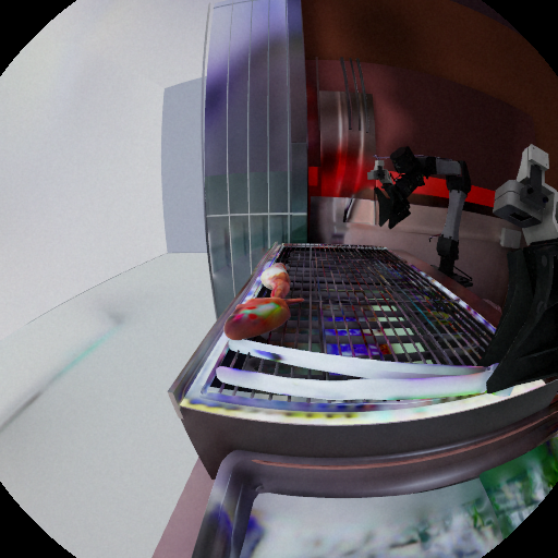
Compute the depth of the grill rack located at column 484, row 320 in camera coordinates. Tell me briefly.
Its depth is about 0.285m.
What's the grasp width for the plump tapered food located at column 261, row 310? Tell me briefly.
Roughly 0.044m.
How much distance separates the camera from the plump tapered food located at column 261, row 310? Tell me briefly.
Somewhere near 0.278m.
